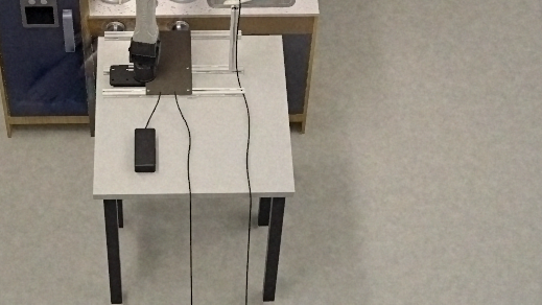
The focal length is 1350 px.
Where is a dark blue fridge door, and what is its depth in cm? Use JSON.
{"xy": [42, 25], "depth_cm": 403.4}
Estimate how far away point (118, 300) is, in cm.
404.8
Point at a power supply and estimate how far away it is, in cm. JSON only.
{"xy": [142, 164], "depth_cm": 360.7}
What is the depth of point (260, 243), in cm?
421.2
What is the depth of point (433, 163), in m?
4.424
